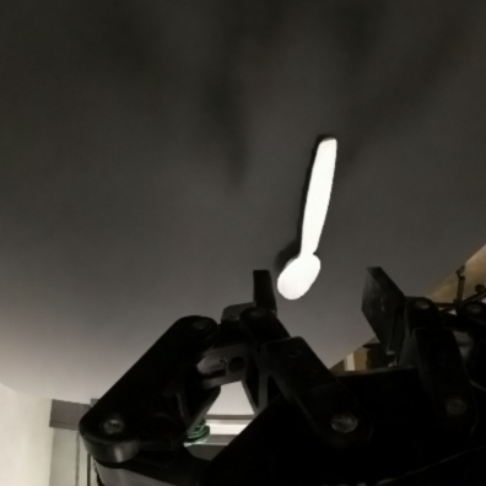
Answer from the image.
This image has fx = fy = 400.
Prompt: The surface at <286, 109>, the surface at <459, 174>: which is nearer to the fingertips?
Response: The surface at <286, 109>.

Prompt: How far should I advance the hand so its fingertips are level with the white utensil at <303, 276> in centimetres?
Response: Around 9.8 cm.

Prompt: lateral offset of the surface at <317, 341> from the end effector's fingertips. (in centimetres)
Response: Right 5.5 cm.

Prompt: Give the vertical distance between the gripper's pointing direction and the surface at <317, 341> in the hand-mounted camera view. (in centimetres)
Response: Down 17.2 cm.

Prompt: The surface at <317, 341>: still ahead of the fingertips after they advance 9 cm in the direction they face? Answer yes or no.
Response: Yes.

